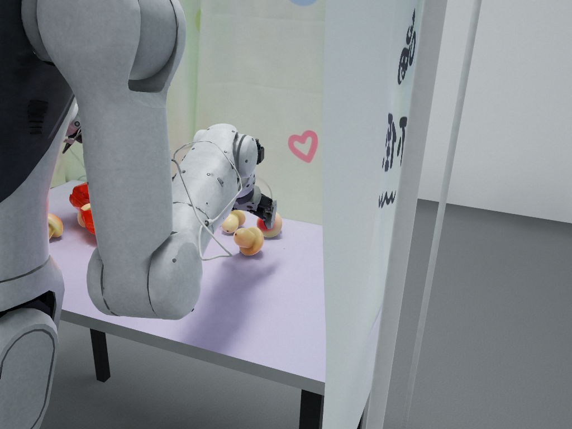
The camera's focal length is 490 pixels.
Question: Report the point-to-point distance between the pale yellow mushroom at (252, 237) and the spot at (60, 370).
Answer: 1.177m

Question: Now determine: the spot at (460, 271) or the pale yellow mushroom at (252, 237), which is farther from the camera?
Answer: the spot at (460, 271)

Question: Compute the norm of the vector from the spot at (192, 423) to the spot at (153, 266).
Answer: 1.247m

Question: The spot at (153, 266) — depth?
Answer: 0.538m

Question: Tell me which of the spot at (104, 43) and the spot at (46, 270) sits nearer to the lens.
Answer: the spot at (104, 43)

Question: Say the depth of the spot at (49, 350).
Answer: 0.707m

